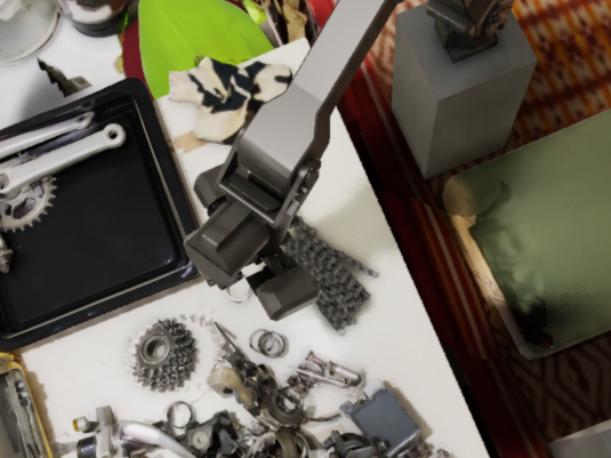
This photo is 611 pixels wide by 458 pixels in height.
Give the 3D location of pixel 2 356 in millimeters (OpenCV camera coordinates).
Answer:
(-388, 164, 1045)

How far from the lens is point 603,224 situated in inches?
50.95

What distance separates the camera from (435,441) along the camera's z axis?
1005 mm

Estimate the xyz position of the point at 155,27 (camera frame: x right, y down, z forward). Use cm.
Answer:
(-25.5, -33.9, 142.7)

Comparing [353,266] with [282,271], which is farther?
[353,266]

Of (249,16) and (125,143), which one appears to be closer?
(125,143)

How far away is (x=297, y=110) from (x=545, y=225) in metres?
0.665

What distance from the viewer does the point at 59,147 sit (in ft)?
3.768

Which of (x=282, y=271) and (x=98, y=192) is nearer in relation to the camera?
(x=282, y=271)

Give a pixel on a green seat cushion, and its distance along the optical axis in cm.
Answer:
(601, 258), 128.0 cm

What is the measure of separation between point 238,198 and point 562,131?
0.730 metres

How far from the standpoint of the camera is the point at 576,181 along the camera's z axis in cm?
131.7

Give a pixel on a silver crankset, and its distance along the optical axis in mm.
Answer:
(29,167), 1109 mm

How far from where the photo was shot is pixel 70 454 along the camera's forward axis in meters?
1.032

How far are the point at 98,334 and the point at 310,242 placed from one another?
29.9cm

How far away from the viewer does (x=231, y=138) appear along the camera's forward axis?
1.124 meters

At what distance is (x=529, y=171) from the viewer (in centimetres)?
132.7

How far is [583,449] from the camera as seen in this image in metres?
1.097

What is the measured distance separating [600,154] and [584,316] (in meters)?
0.255
